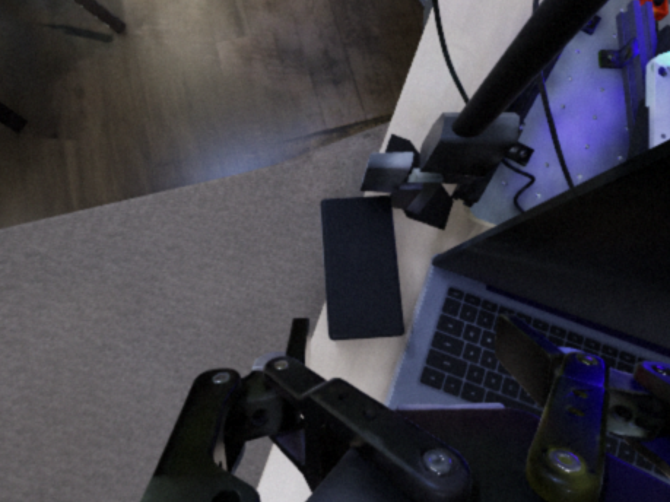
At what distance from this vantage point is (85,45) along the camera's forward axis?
1.22m

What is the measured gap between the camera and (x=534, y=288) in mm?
320

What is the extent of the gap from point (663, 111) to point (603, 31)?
14.2 centimetres

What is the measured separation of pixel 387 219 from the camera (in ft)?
1.14

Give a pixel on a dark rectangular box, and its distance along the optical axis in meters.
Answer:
[367,259], 0.339 meters

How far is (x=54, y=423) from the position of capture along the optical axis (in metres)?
1.00

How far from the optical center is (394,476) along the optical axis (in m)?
0.07

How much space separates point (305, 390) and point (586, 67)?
534 millimetres

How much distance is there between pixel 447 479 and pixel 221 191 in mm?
1195

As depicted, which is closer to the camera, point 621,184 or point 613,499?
point 613,499

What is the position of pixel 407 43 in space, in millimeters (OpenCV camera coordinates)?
(275, -790, 1300)

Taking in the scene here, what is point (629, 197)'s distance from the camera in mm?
148

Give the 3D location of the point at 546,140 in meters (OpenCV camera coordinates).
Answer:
(0.251, -0.131, 0.410)

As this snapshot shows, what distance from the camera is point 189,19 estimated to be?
1264 mm

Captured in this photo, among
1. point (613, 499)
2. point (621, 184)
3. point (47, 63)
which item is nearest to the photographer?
point (613, 499)

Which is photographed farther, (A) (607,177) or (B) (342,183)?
(B) (342,183)

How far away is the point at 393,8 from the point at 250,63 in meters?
0.60

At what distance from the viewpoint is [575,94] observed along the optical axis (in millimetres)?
422
